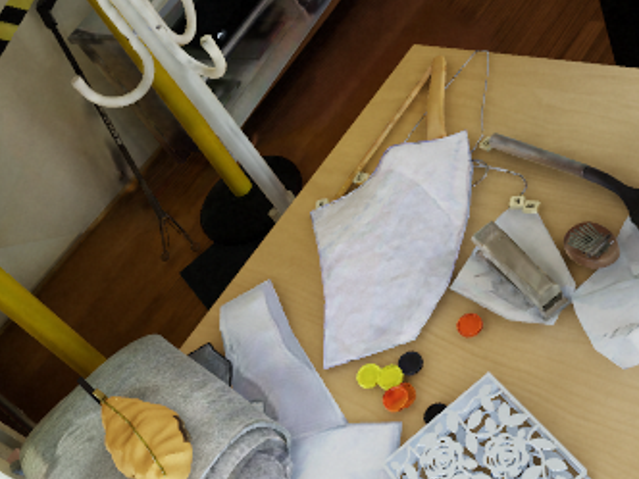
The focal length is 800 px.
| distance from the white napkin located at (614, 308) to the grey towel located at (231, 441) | 457mm |
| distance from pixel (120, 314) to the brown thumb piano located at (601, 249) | 1811mm |
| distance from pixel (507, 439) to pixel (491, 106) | 537mm |
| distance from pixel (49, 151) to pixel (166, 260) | 564mm |
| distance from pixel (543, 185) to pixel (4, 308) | 1080mm |
